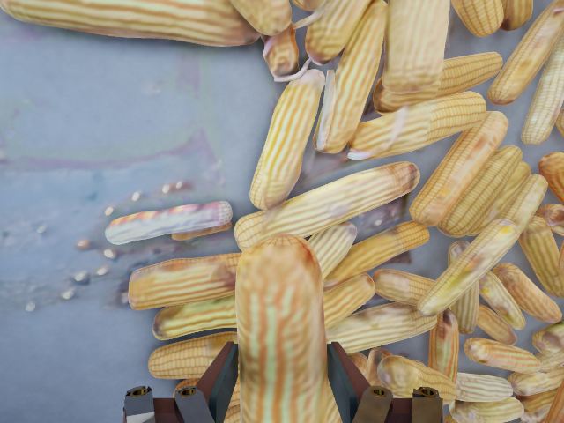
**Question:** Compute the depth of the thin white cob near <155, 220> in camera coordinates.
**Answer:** 0.284 metres

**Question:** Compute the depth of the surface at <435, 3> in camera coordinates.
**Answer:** 0.266 metres

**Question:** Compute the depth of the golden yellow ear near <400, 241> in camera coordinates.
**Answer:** 0.378 metres

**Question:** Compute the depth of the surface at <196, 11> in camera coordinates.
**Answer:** 0.237 metres

